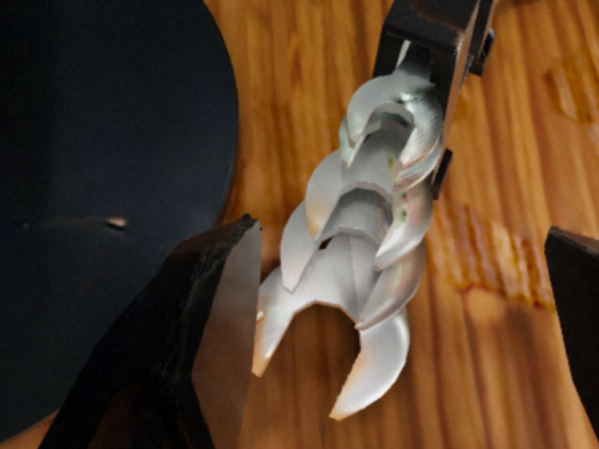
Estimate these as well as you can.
Sideways move to line up with the surface at (157, 43), please.
A: 3.0 inches left
B: 3.0 inches right
A
The surface at (157, 43): how far in front of the fingers, along the direction the hand points?
A: 0.8 inches
B: 1.5 inches
C: 5.7 inches
D: 2.9 inches
D
